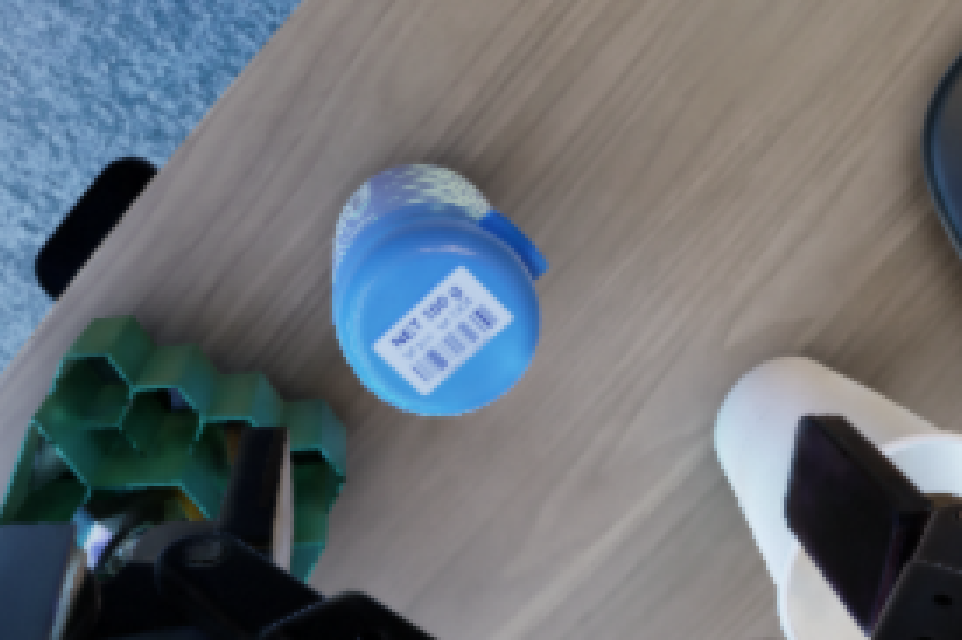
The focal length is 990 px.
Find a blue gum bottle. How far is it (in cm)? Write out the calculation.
Pixel: (470, 292)
Opposite edges: (332, 281), (538, 300)
Apparent span = sqrt((538 - 332)**2 + (300 - 281)**2) = 207 px
Physical span ~ 5.5 cm
Distance from the camera = focal length * physical span / apparent span = 990 * 5.5 / 207 = 26.3 cm
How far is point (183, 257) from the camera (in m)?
0.347
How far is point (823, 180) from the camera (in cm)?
33.9
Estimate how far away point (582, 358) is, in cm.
36.0
